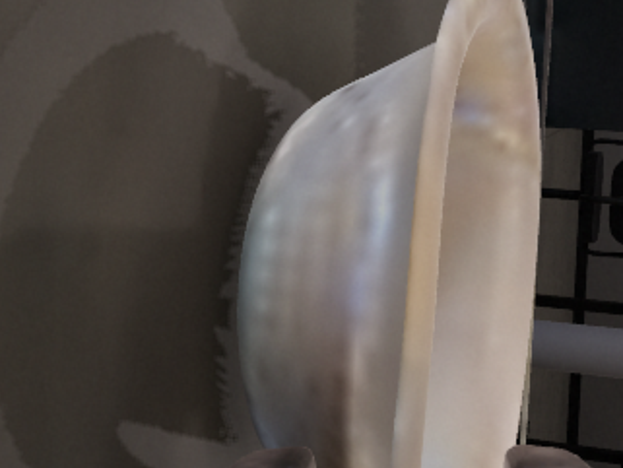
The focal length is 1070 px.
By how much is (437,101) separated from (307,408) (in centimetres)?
6.4

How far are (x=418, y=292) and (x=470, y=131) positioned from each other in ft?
0.388

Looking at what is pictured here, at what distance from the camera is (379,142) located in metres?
0.200

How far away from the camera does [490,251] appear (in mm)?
298

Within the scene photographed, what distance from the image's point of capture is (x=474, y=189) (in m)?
0.292

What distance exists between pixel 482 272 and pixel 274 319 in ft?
0.353

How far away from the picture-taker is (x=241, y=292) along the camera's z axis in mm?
214

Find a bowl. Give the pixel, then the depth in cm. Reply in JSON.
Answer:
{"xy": [367, 298], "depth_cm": 19.0}

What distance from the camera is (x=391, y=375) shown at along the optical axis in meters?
0.187

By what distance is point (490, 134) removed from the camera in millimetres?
282

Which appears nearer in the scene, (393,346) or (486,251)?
(393,346)

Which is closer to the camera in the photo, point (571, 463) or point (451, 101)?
point (571, 463)

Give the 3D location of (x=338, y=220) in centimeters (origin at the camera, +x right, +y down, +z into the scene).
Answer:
(0.5, -0.2, 19.8)

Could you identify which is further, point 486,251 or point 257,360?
point 486,251

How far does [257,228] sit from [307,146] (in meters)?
0.019

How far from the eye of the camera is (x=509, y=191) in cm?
29.3

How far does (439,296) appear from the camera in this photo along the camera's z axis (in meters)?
0.297

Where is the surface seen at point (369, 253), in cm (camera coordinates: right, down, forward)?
(1.0, 0.3, 19.1)
